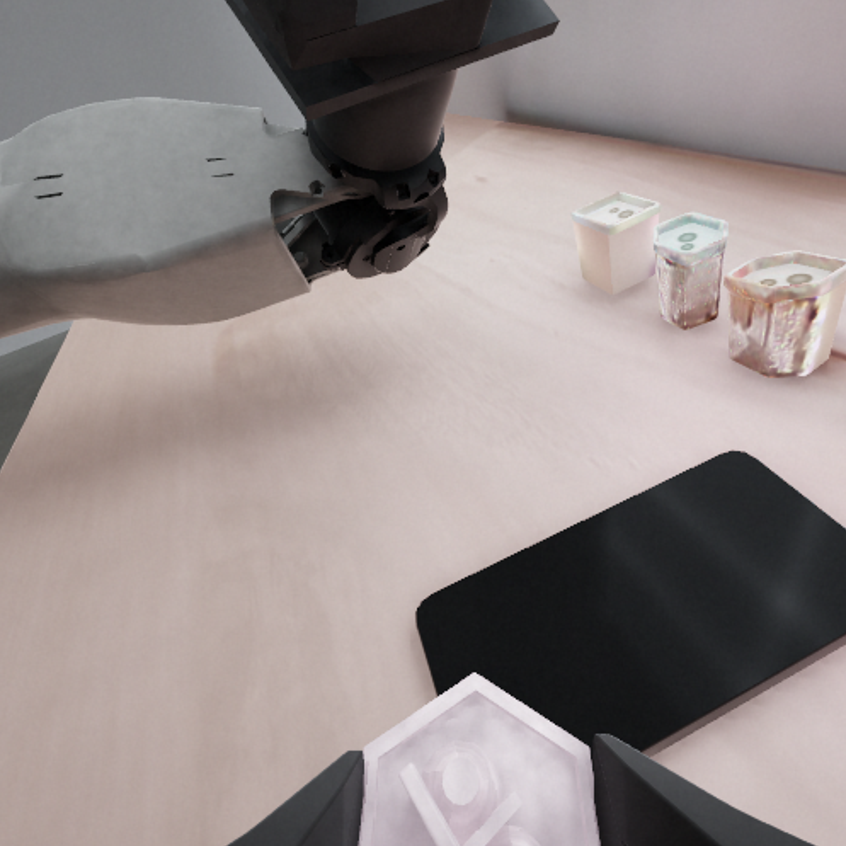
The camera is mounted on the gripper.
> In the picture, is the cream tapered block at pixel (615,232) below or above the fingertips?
In the picture, the cream tapered block at pixel (615,232) is above the fingertips.
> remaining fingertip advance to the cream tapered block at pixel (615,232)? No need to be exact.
Something like 21 cm.
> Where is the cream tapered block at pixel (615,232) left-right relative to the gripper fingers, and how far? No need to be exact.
Best guess: 9 cm right.
